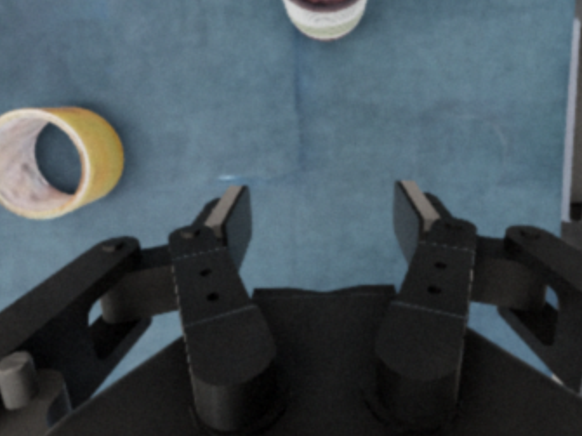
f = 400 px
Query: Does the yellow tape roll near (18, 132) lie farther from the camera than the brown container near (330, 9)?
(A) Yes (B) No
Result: (A)
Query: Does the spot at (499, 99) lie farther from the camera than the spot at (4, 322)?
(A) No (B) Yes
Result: (B)
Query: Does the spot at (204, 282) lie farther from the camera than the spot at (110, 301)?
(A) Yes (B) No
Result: (B)
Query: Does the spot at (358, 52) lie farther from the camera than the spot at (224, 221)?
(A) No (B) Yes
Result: (B)
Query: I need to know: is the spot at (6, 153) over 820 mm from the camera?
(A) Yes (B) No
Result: (B)
